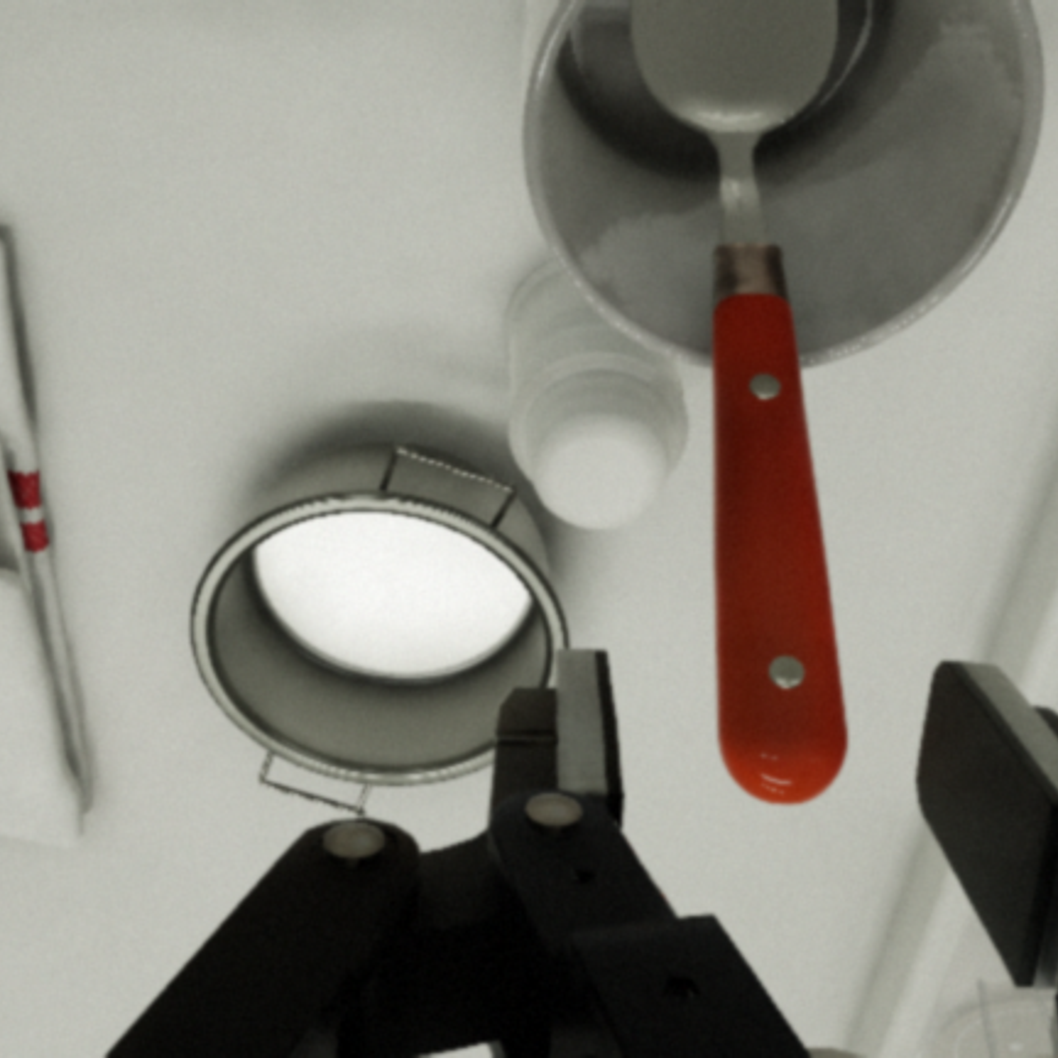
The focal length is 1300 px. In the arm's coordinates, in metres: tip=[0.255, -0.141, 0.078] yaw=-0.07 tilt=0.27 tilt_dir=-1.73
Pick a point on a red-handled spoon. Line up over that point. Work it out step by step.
Red-handled spoon: at (782, 686)
Going straight down, the gripper lands at: (740, 611)
Gap right in the image ≈ 0.005 m
Gap up in the image ≈ -0.004 m
Image right, in the arm's axes = (cos(yaw), sin(yaw)) = (cos(-0.07), sin(-0.07)) = (0.998, -0.070)
Image up, in the arm's axes = (-sin(yaw), cos(yaw)) = (0.070, 0.998)
Move = gap right × image right + gap up × image up = 0.005 × (0.998, -0.070) + (-0.004) × (0.070, 0.998) = (0.005, -0.004) m
Target = tip + move = (0.255, -0.141) + (0.005, -0.004) = (0.260, -0.145) m
Length of the move = √(0.005² + (-0.004)²) = 0.006 m
Lined up before the move (within 0.02 m)? 0.006 < 0.02, so yes
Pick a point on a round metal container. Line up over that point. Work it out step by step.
Round metal container: at (324, 633)
Going straight down, the gripper lands at: (740, 611)
Gap right in the image ≈ -0.090 m
Gap up in the image ≈ -0.131 m
Image right, in the arm's axes = (cos(yaw), sin(yaw)) = (cos(-0.07), sin(-0.07)) = (0.998, -0.070)
Image up, in the arm's axes = (-sin(yaw), cos(yaw)) = (0.070, 0.998)
Move = gap right × image right + gap up × image up = -0.090 × (0.998, -0.070) + (-0.131) × (0.070, 0.998) = (-0.099, -0.124) m
Target = tip + move = (0.255, -0.141) + (-0.099, -0.124) = (0.156, -0.265) m
Length of the move = √((-0.099)² + (-0.124)²) = 0.159 m
Lined up before the move (within 0.02 m)? 0.159 ≥ 0.02, so no
